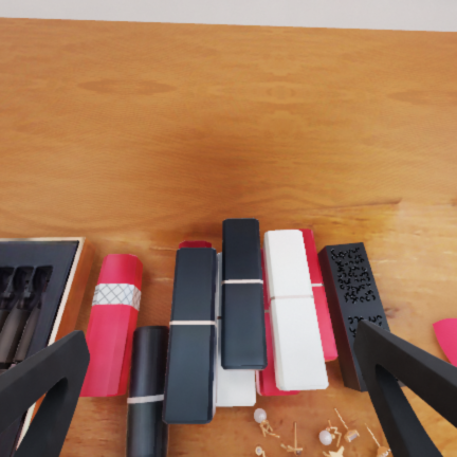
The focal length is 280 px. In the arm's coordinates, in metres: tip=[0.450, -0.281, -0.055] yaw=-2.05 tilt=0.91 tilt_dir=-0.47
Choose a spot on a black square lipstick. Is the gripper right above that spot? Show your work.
Black square lipstick: at (189, 277)
Spot straight below the gripper: (225, 345)
Gap right in the image ≈ -0.016 m
Gap up in the image ≈ 0.030 m
Image right, in the arm's axes = (cos(yaw), sin(yaw)) = (cos(-2.05), sin(-2.05)) = (-0.461, -0.887)
Image up, in the arm's axes = (-sin(yaw), cos(yaw)) = (0.887, -0.461)
Move = gap right * image right + gap up * image up = -0.016 * (-0.461, -0.887) + 0.030 * (0.887, -0.461) = (0.034, 0.000) m
Target = tip + move = (0.450, -0.281) + (0.034, 0.000) = (0.484, -0.281) m
Length of the move = sqrt(0.034^2 + 0.000^2) = 0.034 m
Lined up (within 0.02 m)? 0.034 >= 0.02, so no
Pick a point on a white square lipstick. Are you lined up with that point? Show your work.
White square lipstick: at (298, 324)
Spot straight below the gripper: (225, 345)
Gap right in the image ≈ 0.034 m
Gap up in the image ≈ 0.008 m
Image right, in the arm's axes = (cos(yaw), sin(yaw)) = (cos(-2.05), sin(-2.05)) = (-0.461, -0.887)
Image up, in the arm's axes = (-sin(yaw), cos(yaw)) = (0.887, -0.461)
Move = gap right * image right + gap up * image up = 0.034 * (-0.461, -0.887) + 0.008 * (0.887, -0.461) = (-0.009, -0.034) m
Target = tip + move = (0.450, -0.281) + (-0.009, -0.034) = (0.441, -0.315) m
Length of the move = sqrt((-0.009)^2 + (-0.034)^2) = 0.035 m
Lined up (within 0.02 m)? 0.035 >= 0.02, so no
